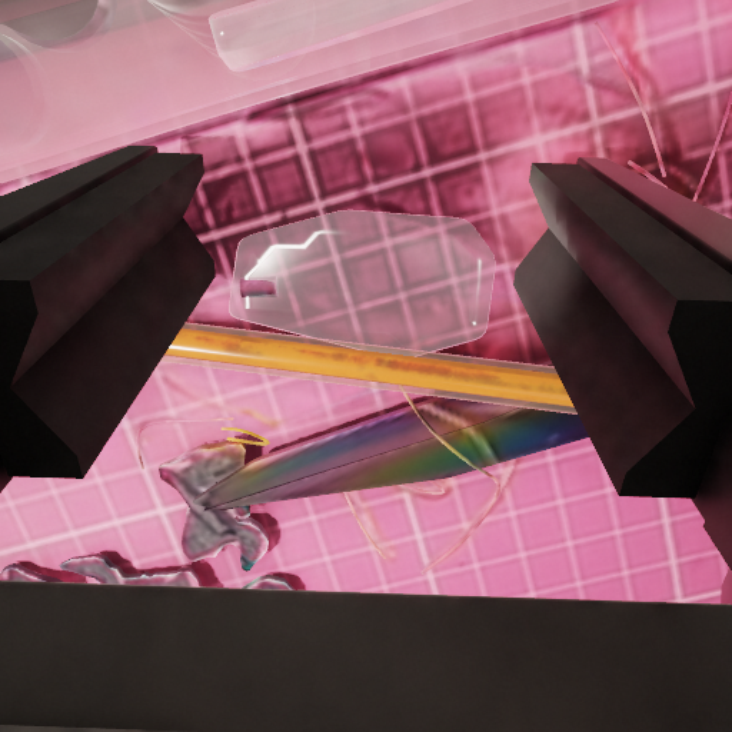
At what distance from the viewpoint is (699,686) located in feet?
0.062

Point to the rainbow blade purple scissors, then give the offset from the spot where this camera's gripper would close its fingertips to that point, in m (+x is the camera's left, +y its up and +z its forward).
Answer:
(340, 459), offset (0.005, -0.044, 0.009)

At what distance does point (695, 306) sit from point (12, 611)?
0.050m

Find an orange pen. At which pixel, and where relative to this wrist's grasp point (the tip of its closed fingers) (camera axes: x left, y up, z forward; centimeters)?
(406, 371), offset (-0.7, -2.7, -0.2)

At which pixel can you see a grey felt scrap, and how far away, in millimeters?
[249,536], 124 millimeters

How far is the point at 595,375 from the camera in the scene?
7.0 cm

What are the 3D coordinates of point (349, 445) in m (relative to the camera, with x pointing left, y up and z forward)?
(0.003, -0.015, 0.114)

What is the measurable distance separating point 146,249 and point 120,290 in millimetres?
11

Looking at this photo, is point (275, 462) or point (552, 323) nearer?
point (552, 323)

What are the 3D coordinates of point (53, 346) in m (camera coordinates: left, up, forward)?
(0.032, 0.002, 0.062)

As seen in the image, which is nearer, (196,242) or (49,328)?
(49,328)

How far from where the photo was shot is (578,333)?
78 mm

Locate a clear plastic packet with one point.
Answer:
[373,285]

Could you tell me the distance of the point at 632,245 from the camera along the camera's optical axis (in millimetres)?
61

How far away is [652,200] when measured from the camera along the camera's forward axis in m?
0.074

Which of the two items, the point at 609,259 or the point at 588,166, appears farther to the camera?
the point at 588,166

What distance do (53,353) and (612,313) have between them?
0.207 ft

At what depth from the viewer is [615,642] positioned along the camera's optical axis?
0.80 inches

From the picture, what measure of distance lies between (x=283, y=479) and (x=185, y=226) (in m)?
0.050

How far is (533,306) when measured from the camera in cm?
9.3

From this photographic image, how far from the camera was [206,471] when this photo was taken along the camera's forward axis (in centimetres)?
12.0
